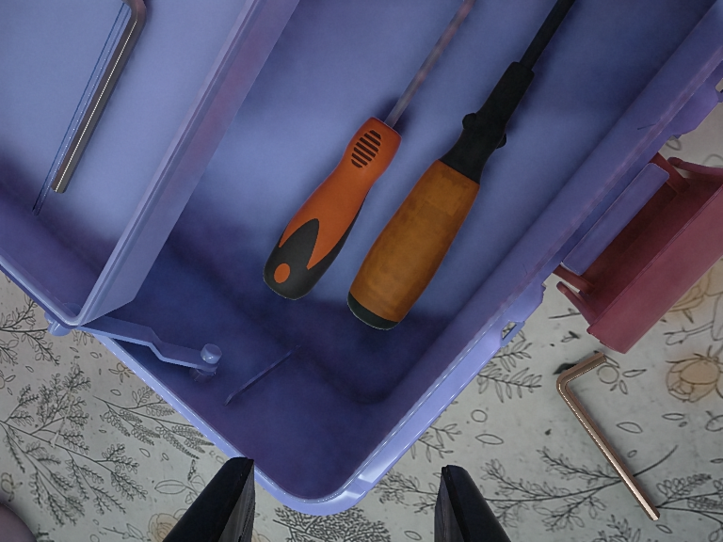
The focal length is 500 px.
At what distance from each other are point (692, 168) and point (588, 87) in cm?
6.7

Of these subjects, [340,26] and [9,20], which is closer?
[9,20]

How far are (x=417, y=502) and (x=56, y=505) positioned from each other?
0.225 m

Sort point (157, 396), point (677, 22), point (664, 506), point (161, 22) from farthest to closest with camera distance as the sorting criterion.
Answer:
1. point (157, 396)
2. point (664, 506)
3. point (677, 22)
4. point (161, 22)

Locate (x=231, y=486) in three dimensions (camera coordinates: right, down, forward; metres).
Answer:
(-0.023, 0.037, 0.086)

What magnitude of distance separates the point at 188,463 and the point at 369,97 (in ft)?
0.688

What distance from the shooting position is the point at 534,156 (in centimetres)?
19.2

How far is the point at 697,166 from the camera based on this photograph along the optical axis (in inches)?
5.08

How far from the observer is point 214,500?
82 millimetres

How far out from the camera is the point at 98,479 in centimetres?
28.9

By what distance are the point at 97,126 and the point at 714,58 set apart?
175 mm

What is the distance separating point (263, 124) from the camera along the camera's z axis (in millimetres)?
222

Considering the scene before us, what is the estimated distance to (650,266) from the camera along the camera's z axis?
4.16 inches

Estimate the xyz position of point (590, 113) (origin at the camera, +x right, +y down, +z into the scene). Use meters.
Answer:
(0.085, -0.058, 0.184)

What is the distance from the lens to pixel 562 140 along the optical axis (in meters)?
0.188

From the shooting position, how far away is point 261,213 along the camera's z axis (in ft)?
0.752

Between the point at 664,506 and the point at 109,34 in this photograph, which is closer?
the point at 109,34
